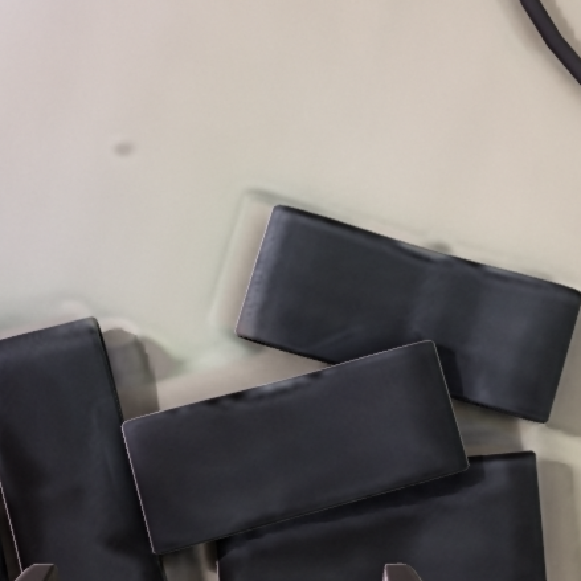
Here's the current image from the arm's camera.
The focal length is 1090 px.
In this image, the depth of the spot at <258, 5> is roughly 210 millimeters.
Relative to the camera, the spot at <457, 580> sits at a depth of 188 millimeters.
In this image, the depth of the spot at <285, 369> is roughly 199 millimeters.
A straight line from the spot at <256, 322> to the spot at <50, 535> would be 52 millimeters long.
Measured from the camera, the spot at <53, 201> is 204 millimeters away.
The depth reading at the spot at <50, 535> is 189 millimeters.
